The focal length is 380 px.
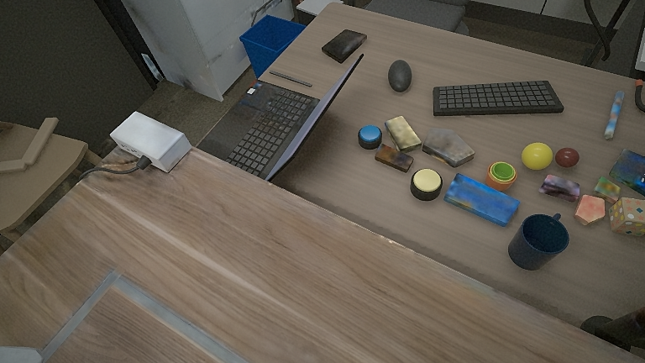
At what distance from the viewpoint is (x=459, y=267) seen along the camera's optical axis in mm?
723

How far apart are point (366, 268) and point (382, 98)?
547mm

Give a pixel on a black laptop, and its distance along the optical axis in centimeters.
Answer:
(256,121), 97.2 centimeters

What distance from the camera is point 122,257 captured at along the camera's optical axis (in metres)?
0.637

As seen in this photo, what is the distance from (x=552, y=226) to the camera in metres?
0.675

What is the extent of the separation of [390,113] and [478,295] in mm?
541

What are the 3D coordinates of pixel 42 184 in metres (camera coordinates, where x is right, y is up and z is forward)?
(-0.985, -0.010, 1.320)

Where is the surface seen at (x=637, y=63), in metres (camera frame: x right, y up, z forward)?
(0.824, 0.309, 0.984)

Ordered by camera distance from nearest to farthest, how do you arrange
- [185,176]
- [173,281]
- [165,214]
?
[173,281]
[165,214]
[185,176]

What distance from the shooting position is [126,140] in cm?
72.1

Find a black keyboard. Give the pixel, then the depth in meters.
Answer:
(522, 97), 0.907 meters

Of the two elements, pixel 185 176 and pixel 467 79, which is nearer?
pixel 185 176

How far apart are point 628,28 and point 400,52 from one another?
91.6 cm

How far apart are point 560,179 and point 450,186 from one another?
0.720 feet

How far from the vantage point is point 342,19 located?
119.4cm

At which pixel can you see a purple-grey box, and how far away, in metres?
(568, 193), 0.755 metres

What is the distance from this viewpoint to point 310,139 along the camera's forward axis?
93.9 centimetres

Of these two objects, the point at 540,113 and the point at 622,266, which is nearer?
the point at 622,266

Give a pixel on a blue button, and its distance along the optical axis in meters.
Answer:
(370, 133), 0.885 meters

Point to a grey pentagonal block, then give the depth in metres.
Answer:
[445,148], 0.848 metres

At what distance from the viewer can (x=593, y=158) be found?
82.0 centimetres

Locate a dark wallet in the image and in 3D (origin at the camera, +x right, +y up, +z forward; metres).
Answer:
[332,49], at (0.031, 0.383, 1.093)

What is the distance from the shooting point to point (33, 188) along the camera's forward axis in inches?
51.75
